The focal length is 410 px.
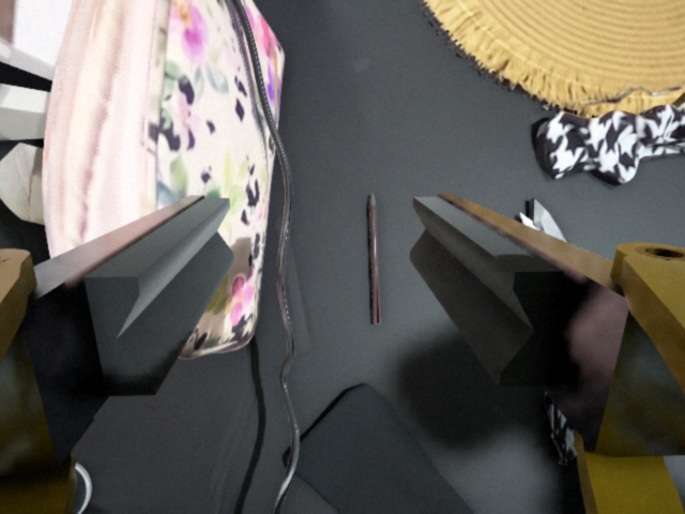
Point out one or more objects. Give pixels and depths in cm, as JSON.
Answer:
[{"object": "black power cord", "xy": [288, 215], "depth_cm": 24.4}, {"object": "slender pencil", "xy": [374, 229], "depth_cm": 29.3}]

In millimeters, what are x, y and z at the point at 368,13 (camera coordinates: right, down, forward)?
(20, -187, 318)

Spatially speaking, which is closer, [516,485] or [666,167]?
[516,485]

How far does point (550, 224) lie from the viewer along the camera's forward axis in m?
0.299

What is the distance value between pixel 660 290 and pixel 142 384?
68 millimetres

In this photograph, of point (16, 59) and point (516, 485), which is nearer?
point (16, 59)

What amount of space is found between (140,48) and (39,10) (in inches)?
5.21

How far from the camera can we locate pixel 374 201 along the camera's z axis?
11.65 inches

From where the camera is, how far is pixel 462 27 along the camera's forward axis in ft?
1.047

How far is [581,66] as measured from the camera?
0.319 meters

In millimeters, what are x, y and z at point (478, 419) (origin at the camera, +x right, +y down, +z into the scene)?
(94, 112, 286)

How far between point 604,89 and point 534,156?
0.076 m

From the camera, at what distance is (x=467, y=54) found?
0.317m

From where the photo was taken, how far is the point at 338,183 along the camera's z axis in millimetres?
300

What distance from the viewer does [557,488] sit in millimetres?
284

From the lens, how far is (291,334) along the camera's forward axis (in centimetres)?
23.7

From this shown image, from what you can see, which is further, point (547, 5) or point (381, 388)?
point (547, 5)

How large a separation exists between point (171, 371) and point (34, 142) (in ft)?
0.629
